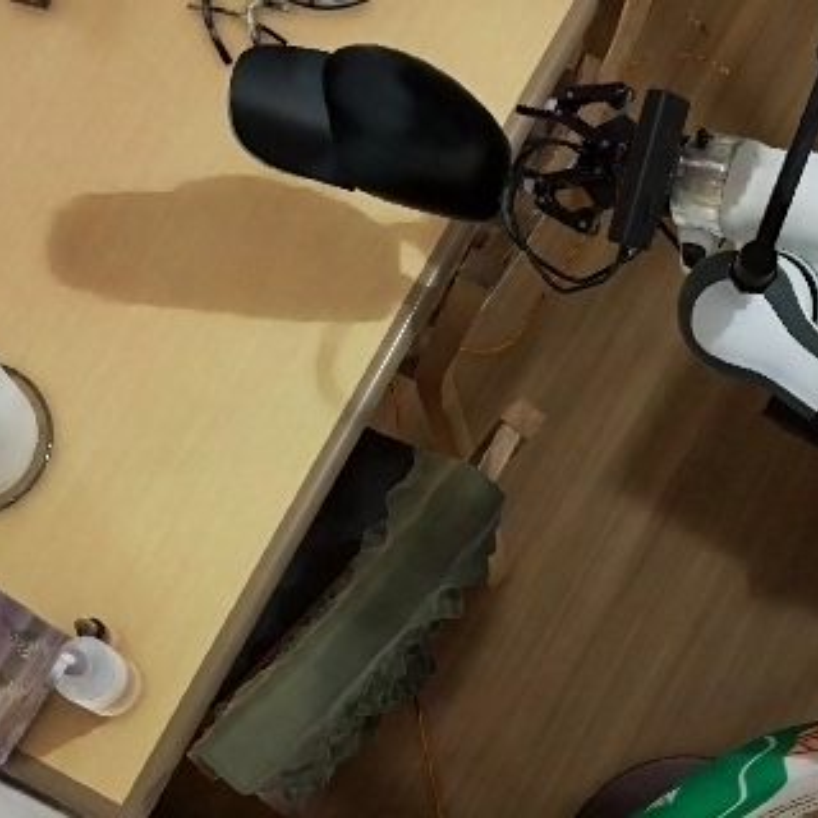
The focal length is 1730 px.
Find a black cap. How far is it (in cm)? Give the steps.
Location: (366, 98)
Edges: (230, 80), (510, 159)
Size in pixels = √((510 − 230)² + (159 − 80)²) = 291 px
Actual size ≈ 26.4 cm
Distance = focal length × actual size / size in pixels = 1730 × 26.4 / 291 = 156.9 cm
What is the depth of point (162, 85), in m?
1.89
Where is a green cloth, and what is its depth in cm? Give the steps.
Location: (374, 635)
Edges: (243, 794), (488, 478)
Size in pixels = √((488 − 243)² + (794 − 478)²) = 400 px
Actual size ≈ 37.2 cm
Distance = focal length × actual size / size in pixels = 1730 × 37.2 / 400 = 160.9 cm
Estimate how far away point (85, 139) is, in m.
1.87
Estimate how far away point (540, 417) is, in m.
1.69
